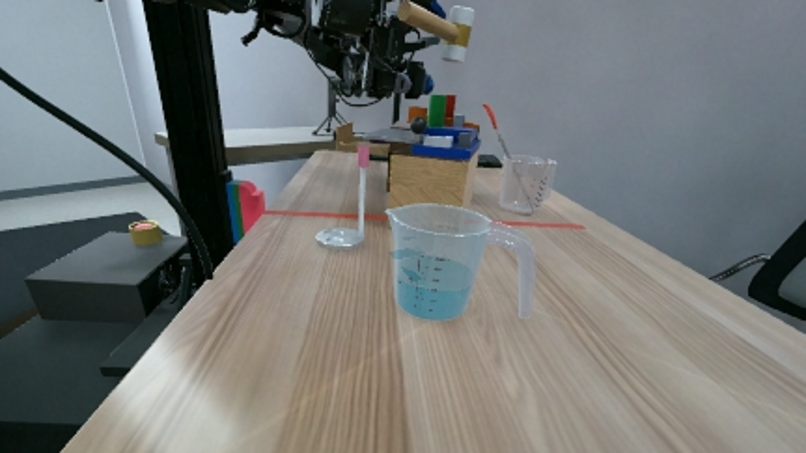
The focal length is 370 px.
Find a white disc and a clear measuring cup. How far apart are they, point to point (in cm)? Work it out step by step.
White disc: at (349, 241), depth ≈ 49.5 cm
Clear measuring cup: at (446, 241), depth ≈ 30.1 cm
Offset across the image ≈ 9.6 cm
Depth offset = 49.5 - 30.1 = 19.4 cm
Total distance = sqrt(offset across the image^2 + depth offset^2) = sqrt(9.6^2 + 19.4^2) = 21.6 cm
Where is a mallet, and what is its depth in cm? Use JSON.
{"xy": [452, 53], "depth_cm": 50.0}
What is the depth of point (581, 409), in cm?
26.2
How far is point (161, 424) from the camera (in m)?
0.23
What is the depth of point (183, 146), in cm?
54.3
